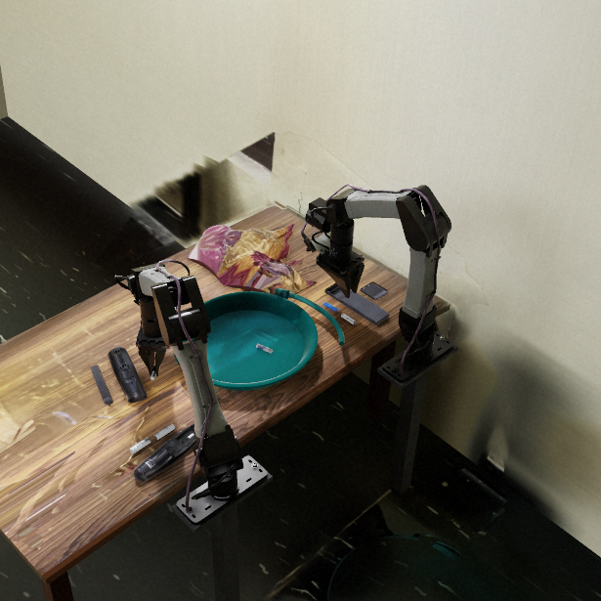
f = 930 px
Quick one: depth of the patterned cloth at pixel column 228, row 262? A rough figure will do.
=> about 2.6 meters
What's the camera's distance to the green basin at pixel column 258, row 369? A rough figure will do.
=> about 2.3 meters
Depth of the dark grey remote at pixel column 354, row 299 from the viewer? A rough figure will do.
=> about 2.5 meters
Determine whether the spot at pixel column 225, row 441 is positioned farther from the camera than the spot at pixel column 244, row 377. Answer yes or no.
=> no
